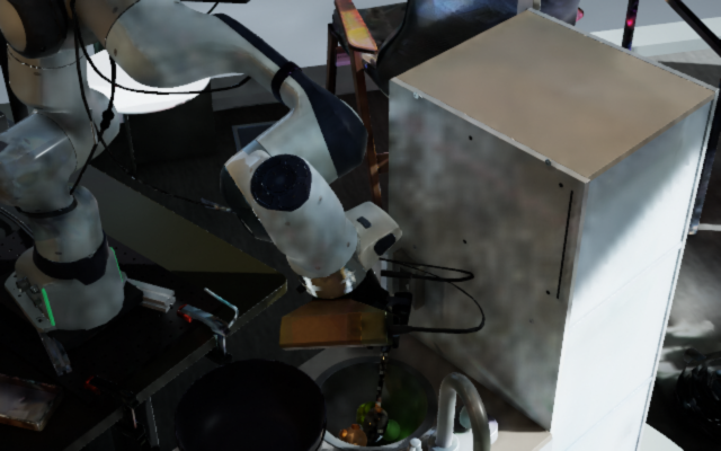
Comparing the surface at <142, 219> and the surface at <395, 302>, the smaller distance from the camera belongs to the surface at <395, 302>.
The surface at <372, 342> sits 1.25 m from the camera.
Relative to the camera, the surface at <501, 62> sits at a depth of 1.32 m.
